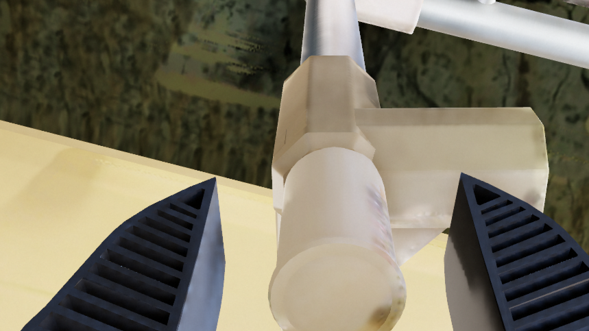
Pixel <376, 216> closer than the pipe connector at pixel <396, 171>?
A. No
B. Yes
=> B.
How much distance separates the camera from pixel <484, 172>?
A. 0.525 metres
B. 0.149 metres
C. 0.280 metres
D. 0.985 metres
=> B.
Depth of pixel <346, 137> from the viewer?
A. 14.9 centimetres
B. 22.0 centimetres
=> A.
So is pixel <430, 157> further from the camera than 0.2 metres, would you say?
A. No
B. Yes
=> A.
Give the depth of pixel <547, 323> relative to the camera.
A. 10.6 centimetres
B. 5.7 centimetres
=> A.
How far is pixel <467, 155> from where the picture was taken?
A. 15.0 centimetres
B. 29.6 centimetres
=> A.
